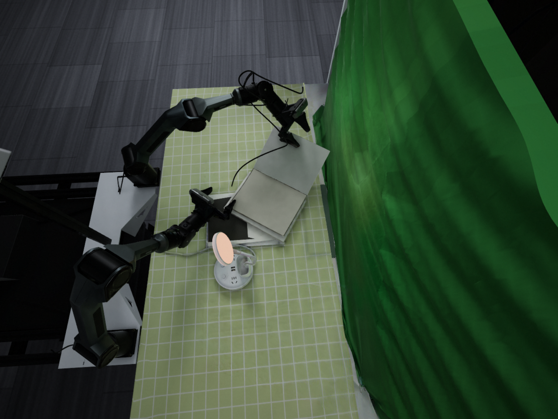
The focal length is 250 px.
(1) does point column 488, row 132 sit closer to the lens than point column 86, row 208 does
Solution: Yes.
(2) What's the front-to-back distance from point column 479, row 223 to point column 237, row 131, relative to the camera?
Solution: About 32.6 inches further away.
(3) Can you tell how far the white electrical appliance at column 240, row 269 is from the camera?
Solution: Estimated at 34.2 inches.
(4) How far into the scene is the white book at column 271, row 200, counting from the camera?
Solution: 37.7 inches, roughly.
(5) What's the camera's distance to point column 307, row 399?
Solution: 29.9 inches from the camera.
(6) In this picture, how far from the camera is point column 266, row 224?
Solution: Approximately 36.2 inches.
